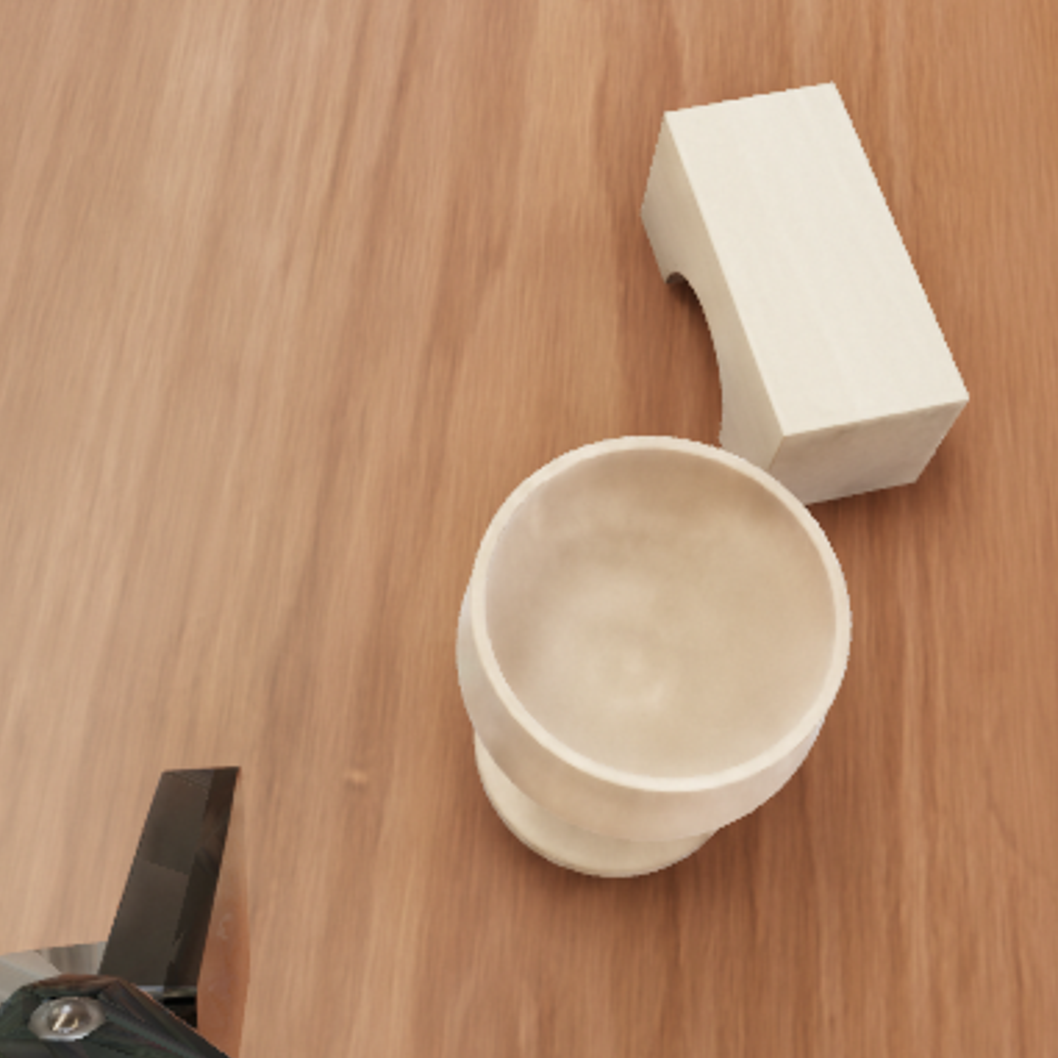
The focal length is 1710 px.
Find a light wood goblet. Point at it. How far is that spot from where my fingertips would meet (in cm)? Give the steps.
Where the fingertips would meet: at (688, 794), depth ≈ 16.8 cm
Light wood goblet: at (645, 553), depth ≈ 23.1 cm
Ahead = object depth − fingertip depth = 23.1 − 16.8 = 6.3 cm
Right of the fingertips ≈ 0.4 cm
Down from the fingertips ≈ -1.9 cm
Distance = √(ahead² + right² + down²) = √(6.3² + 0.4² + (-1.9)²) = 6.6 cm
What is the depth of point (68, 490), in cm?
27.7
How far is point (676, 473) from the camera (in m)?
0.223
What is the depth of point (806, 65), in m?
0.319
